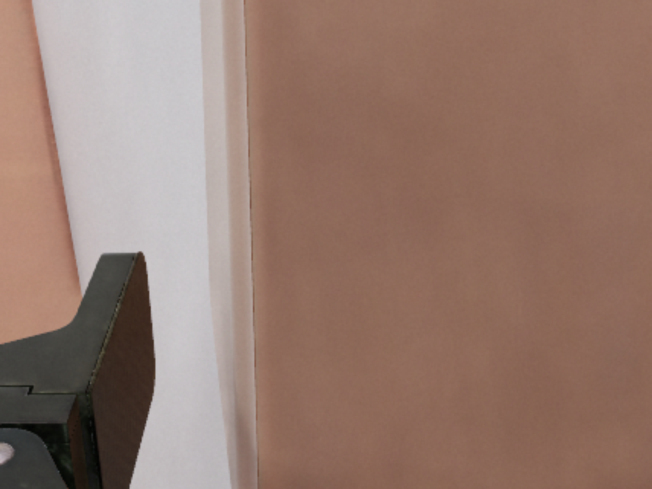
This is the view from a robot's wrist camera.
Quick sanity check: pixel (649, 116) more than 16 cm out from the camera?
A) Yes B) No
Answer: B) No
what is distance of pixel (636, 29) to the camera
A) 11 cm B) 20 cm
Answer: A) 11 cm
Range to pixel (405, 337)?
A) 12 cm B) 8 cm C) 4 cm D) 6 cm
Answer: A) 12 cm
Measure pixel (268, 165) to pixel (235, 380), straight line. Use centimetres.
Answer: 3 cm
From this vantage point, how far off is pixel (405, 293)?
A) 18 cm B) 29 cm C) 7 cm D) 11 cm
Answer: D) 11 cm
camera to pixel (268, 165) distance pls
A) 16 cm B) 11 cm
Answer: B) 11 cm
